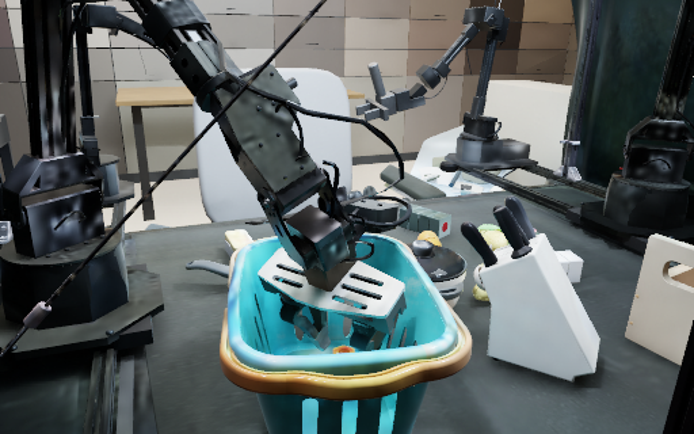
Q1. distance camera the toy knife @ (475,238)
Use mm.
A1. It's roughly 552 mm from the lens.

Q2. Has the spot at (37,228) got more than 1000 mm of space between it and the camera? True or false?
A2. false

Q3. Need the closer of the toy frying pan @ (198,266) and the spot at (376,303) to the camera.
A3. The spot at (376,303) is closer.

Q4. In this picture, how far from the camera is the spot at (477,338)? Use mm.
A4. 625 mm.

